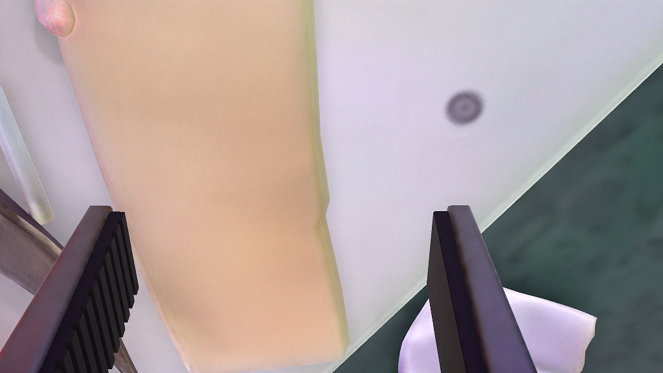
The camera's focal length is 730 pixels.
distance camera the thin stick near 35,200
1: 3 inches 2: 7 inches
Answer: 2
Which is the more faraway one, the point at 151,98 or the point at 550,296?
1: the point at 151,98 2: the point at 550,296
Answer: 2
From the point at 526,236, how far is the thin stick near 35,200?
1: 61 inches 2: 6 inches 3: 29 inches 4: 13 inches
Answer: 2
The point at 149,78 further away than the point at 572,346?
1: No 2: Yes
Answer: 1
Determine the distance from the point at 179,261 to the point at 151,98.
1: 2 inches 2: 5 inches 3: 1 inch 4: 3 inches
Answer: 1
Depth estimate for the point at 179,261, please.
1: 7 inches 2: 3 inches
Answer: 1
